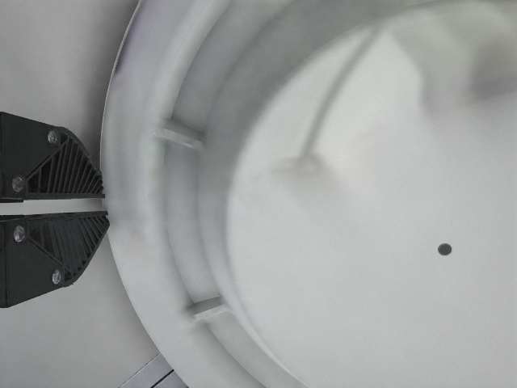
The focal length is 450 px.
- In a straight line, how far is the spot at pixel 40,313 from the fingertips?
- Around 7.1 centimeters, I'd say.
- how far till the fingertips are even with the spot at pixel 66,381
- 4.2 centimeters more.
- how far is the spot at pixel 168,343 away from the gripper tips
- It measures 6.6 centimeters.
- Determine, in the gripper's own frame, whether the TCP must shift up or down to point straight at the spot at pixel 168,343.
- The gripper should go down.
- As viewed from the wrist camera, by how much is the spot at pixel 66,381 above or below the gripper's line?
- Around 8.9 centimeters down, I think.
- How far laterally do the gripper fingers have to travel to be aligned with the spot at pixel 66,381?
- Should be 3.1 centimeters left.
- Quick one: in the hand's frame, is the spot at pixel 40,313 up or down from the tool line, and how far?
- Move the gripper 5.0 centimeters down.
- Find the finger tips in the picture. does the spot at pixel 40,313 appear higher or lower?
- The spot at pixel 40,313 is lower in the picture.
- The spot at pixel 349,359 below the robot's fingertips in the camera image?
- Yes.
